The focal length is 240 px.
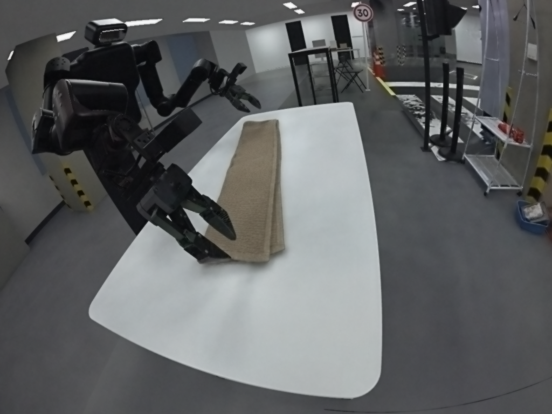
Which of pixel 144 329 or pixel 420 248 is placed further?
pixel 420 248

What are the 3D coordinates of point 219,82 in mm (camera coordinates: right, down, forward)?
(-249, -549, 942)

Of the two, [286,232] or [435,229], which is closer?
[286,232]

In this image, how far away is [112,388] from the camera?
853 mm

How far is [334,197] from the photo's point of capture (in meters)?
0.524

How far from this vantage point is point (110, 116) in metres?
0.254

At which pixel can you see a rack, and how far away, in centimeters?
(494,176), 125.6 centimeters

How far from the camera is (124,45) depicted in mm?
642

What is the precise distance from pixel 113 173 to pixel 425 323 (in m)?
1.269

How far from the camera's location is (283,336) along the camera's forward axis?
305 mm

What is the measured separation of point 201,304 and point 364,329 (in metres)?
0.266

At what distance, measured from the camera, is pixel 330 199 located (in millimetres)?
520

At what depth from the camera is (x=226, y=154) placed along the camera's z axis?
870mm

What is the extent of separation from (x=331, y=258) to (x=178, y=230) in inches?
9.88

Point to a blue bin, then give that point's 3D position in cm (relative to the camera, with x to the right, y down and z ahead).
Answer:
(539,230), at (184.4, 16.8, 92.9)

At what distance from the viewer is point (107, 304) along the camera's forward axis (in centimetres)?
40.7

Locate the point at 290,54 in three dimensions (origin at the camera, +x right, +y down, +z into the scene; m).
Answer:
(0.124, -1.277, 1.728)

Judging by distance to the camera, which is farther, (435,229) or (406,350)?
(435,229)

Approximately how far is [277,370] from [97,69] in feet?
3.176
